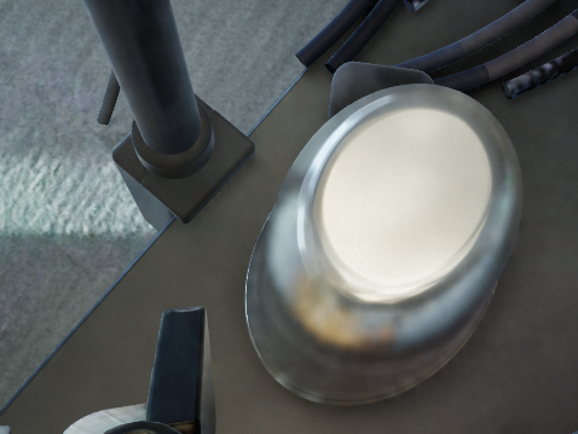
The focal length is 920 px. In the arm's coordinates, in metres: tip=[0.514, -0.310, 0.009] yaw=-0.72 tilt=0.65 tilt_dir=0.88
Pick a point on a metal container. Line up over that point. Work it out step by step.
Metal container: pixel (356, 220)
Where the gripper would land: (395, 370)
Offset right in the image ~ -0.009 m
Offset up in the image ~ 0.033 m
Image right, in the arm's axes = (cos(yaw), sin(yaw)) = (cos(-0.72), sin(-0.72)) = (0.752, -0.659)
Image up, in the arm's axes = (-sin(yaw), cos(yaw)) = (0.659, 0.752)
Move = offset right * image right + offset up * image up = -0.009 * (0.752, -0.659) + 0.033 * (0.659, 0.752) = (0.015, 0.031) m
Target = tip + move = (0.514, -0.310) + (0.015, 0.031) = (0.529, -0.279) m
Distance to move = sqrt(0.015**2 + 0.031**2) = 0.034 m
Lined up before moving (within 0.02 m)? 0.034 >= 0.02, so no
